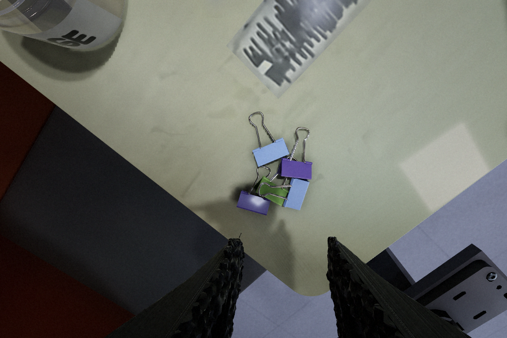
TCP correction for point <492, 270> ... Right by 21.6 cm, down by 10.6 cm.
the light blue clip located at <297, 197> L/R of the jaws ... Right.
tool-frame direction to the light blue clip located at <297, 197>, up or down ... Down.
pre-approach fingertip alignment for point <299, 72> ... Right by 1.4 cm, up by 8.0 cm.
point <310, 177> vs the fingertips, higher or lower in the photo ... Higher.
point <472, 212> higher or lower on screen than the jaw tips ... Higher.
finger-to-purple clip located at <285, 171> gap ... 10.1 cm.
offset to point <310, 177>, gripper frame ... Right by 2.7 cm, down by 1.3 cm, forward by 10.7 cm.
